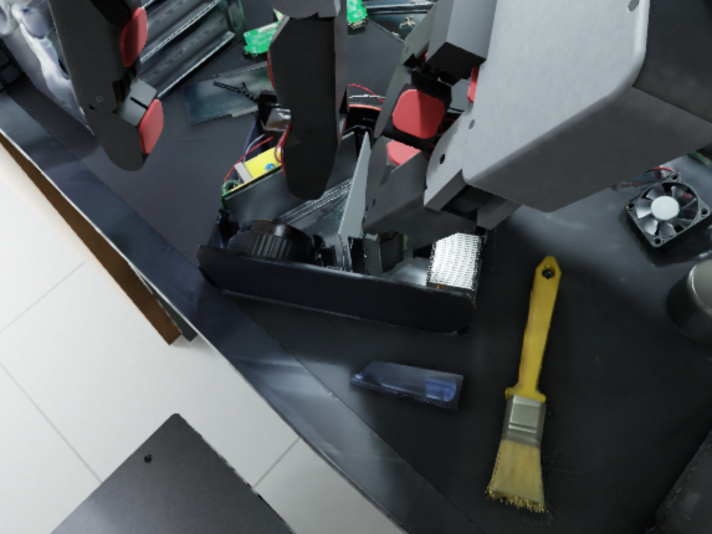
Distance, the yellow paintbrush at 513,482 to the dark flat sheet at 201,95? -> 0.436m
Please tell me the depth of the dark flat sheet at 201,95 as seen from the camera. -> 0.635m
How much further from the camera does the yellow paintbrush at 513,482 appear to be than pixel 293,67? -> 0.071m
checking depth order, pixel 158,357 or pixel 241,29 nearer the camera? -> Pixel 241,29
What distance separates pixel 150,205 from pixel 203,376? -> 0.763m
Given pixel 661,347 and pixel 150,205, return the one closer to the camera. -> Pixel 661,347
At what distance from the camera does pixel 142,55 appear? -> 0.587m
